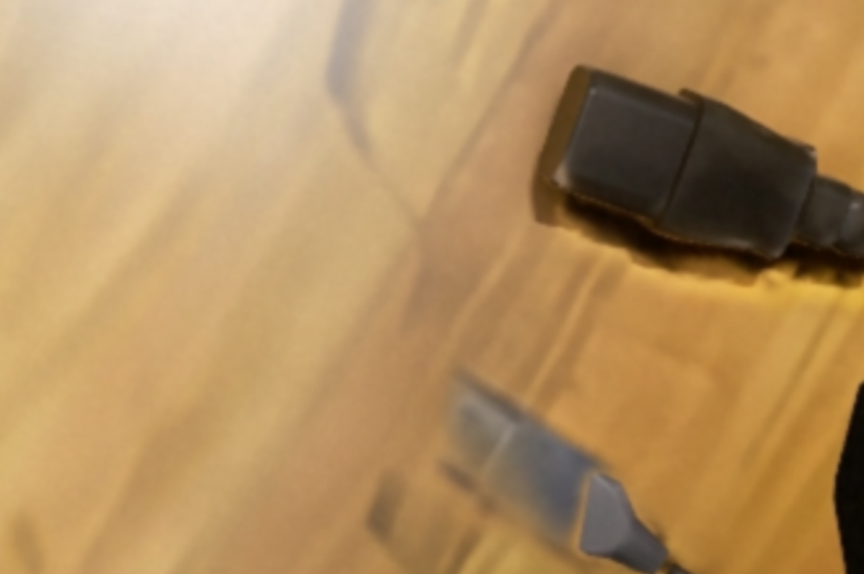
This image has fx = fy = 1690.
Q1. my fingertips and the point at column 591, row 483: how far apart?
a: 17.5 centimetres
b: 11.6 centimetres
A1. a

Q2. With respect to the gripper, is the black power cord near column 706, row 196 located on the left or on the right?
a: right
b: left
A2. a

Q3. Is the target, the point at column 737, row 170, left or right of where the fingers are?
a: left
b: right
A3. b

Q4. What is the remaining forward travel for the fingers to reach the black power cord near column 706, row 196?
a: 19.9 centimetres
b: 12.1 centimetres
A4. b

